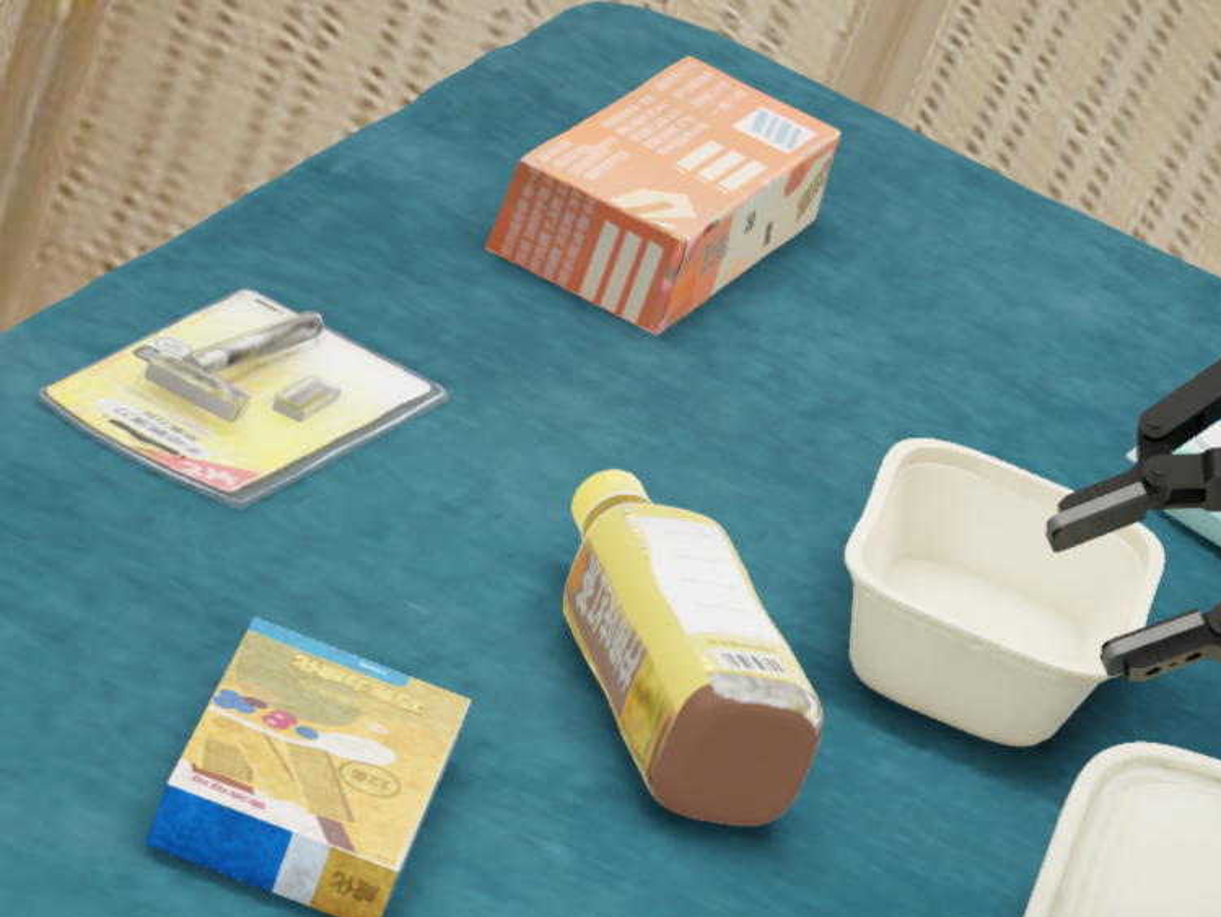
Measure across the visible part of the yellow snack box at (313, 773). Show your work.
Actual span ≈ 8.8 cm
Edge pixels: (195, 728), (424, 816)
Apparent span = √((424 - 195)² + (816 - 728)²) = 245 px
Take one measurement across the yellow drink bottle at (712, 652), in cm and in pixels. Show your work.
Actual span ≈ 7.1 cm
Edge pixels: (610, 703), (773, 622)
Apparent span = √((773 - 610)² + (703 - 622)²) = 182 px
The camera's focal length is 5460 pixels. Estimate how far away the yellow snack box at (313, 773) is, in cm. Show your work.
Distance from the camera = focal length · actual span / apparent span = 5460 · 8.8 / 245 = 196.1 cm
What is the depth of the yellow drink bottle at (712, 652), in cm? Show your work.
Distance from the camera = focal length · actual span / apparent span = 5460 · 7.1 / 182 = 213.0 cm
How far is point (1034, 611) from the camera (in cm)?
239.0
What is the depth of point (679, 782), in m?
2.09
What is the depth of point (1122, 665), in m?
2.00
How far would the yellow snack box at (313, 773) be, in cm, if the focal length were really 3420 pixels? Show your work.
Distance from the camera = focal length · actual span / apparent span = 3420 · 8.8 / 245 = 122.8 cm
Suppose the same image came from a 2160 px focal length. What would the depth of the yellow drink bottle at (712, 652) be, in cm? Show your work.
Distance from the camera = focal length · actual span / apparent span = 2160 · 7.1 / 182 = 84.3 cm
